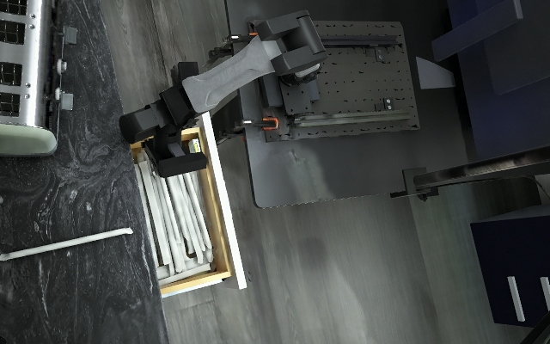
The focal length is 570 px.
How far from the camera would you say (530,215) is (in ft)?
7.62

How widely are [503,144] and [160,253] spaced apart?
2.986 ft

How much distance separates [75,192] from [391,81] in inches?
34.17

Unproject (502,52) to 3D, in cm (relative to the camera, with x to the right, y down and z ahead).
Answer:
(56.7, -29.7, 141.2)

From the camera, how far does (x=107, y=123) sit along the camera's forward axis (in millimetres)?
1152

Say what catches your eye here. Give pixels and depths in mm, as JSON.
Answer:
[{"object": "wrapped straw", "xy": [175, 229], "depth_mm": 1285}]

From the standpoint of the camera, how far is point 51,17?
97.9 centimetres

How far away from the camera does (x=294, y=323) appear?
216.8cm

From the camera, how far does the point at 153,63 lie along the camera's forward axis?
210.7cm

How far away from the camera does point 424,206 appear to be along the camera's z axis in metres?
2.49

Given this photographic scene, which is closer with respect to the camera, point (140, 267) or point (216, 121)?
point (140, 267)

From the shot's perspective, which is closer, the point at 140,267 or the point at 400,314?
the point at 140,267

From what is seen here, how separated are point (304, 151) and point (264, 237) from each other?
832 millimetres

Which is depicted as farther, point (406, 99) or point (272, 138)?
point (406, 99)

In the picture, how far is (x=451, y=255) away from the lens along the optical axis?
250.8 cm

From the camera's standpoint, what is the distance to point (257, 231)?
2166 mm

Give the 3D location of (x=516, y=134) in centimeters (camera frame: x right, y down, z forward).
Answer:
(61.0, -9.4, 142.7)

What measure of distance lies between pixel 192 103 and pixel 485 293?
1.99 meters
